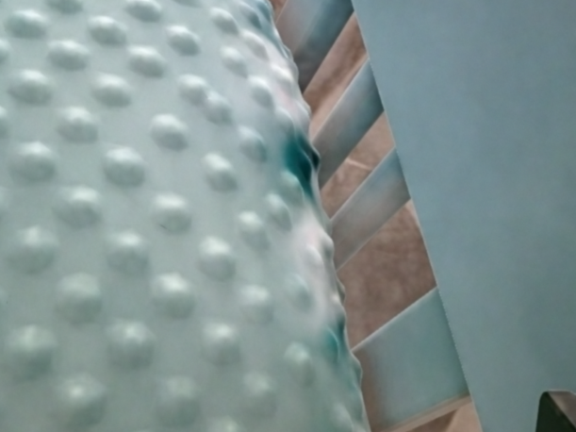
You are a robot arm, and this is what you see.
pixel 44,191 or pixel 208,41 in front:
Pixel 44,191
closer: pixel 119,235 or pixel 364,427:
Pixel 119,235
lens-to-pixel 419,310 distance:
26.9 cm
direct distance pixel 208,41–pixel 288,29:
11.2 cm
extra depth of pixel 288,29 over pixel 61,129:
15.4 cm
